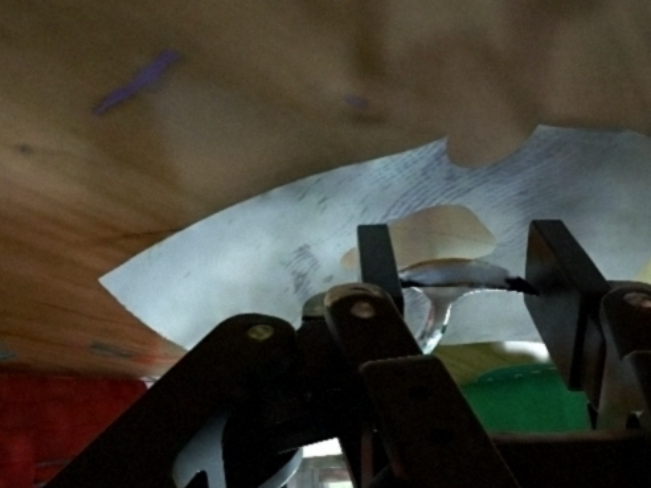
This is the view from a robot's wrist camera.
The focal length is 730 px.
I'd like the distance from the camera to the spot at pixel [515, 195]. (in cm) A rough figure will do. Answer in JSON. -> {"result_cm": 18}
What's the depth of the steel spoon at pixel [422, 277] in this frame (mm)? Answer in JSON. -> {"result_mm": 152}
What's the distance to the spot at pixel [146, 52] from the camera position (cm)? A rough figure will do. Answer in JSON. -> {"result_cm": 12}
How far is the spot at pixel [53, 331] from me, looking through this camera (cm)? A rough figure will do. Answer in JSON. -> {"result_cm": 28}
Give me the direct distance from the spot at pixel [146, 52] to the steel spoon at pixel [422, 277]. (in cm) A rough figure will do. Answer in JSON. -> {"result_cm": 7}
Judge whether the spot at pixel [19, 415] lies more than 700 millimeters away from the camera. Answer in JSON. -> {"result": false}
